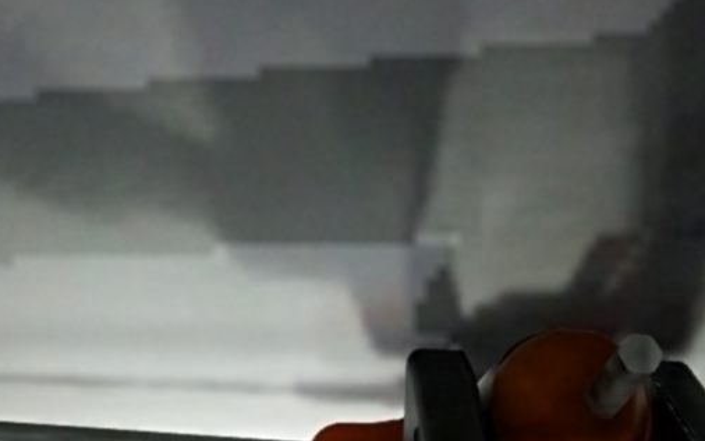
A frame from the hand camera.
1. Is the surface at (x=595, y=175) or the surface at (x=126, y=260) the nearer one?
The surface at (x=595, y=175) is nearer the lens.
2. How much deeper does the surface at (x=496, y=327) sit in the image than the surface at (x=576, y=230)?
The surface at (x=496, y=327) is farther by 3.1 cm.
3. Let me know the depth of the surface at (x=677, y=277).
13.9 cm or so.
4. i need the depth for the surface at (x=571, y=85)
The camera is 9.9 cm from the surface at (x=571, y=85).
